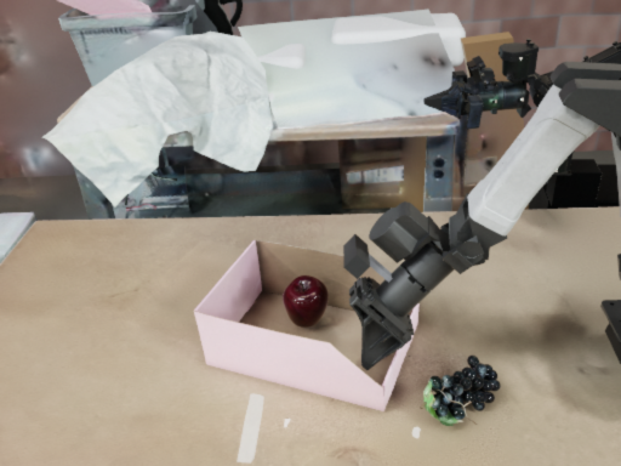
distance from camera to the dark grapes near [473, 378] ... 0.885 metres
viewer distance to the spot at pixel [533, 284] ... 1.143 metres
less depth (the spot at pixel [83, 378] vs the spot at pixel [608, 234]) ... the spot at pixel [83, 378]
